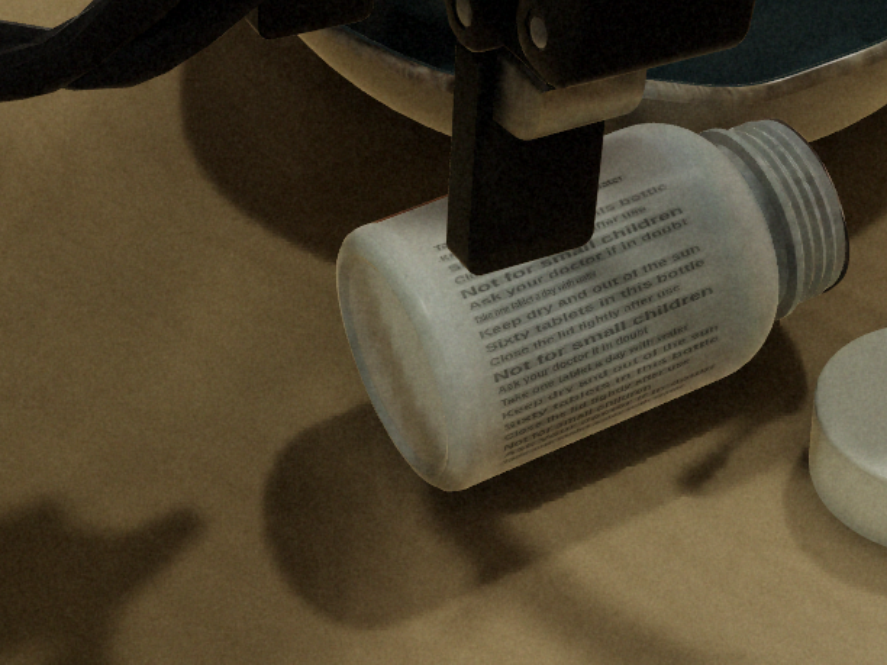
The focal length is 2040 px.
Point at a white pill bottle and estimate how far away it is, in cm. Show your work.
Pixel: (523, 375)
Edge pixels: (362, 379), (830, 178)
Span in pixels = √((830 - 362)² + (379 - 178)²) = 509 px
Physical span ≈ 9.5 cm
Depth = focal length · physical span / span in pixels = 2040 · 9.5 / 509 = 38.1 cm
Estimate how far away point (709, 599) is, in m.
0.35
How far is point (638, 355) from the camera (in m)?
0.36
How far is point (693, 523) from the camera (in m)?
0.37
